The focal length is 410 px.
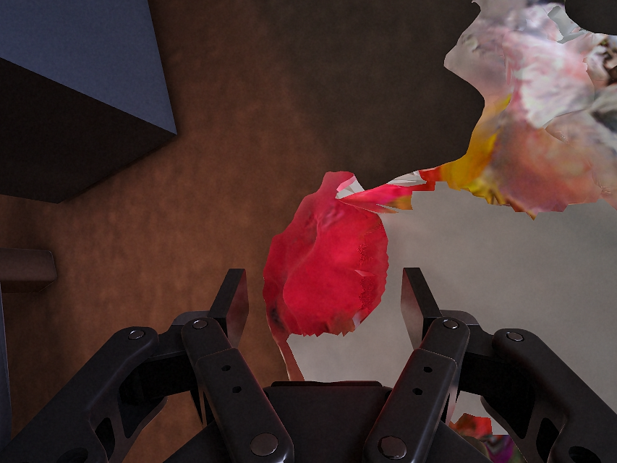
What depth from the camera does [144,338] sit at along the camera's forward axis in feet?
0.413

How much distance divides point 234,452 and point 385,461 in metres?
0.030

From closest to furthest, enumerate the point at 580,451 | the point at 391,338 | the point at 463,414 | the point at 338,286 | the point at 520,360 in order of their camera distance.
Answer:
1. the point at 580,451
2. the point at 520,360
3. the point at 338,286
4. the point at 463,414
5. the point at 391,338

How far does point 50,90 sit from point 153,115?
6.5 centimetres

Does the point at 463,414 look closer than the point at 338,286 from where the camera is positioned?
No

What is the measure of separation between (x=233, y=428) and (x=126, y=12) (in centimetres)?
30.1

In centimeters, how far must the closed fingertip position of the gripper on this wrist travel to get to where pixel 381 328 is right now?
4.5

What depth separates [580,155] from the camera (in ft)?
0.336

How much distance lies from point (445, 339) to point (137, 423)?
0.096 metres

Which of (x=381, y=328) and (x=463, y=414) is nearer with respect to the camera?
(x=463, y=414)

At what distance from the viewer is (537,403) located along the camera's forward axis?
10.7cm

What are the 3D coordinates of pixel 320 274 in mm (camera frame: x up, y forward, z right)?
(-15, 141, 4)

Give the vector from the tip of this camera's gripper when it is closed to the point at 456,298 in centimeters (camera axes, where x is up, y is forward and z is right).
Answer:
(-0.8, 0.8, 6.2)

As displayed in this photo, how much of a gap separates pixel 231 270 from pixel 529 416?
0.384 ft

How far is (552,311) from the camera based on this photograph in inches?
6.86

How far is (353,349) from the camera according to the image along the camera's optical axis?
0.208 m

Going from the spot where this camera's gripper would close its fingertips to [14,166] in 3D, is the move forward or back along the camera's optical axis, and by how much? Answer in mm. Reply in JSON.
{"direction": "forward", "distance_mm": 91}

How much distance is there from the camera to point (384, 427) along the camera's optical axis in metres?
0.088

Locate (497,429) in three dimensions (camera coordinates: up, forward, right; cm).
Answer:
(-7.8, 16.1, 7.5)

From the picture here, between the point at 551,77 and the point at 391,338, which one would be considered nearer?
the point at 551,77

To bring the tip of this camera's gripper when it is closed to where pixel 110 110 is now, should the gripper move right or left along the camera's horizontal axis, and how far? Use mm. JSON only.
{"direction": "left", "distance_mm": 124}

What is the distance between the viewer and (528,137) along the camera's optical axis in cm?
10.5

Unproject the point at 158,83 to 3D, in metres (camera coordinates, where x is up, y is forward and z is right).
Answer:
(0.104, 0.292, -0.105)

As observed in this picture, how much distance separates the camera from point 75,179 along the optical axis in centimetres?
31.1

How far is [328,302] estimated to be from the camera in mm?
144

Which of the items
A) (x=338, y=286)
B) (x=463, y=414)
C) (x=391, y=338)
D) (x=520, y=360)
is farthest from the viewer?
(x=391, y=338)

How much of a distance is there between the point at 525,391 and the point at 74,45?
0.273 metres
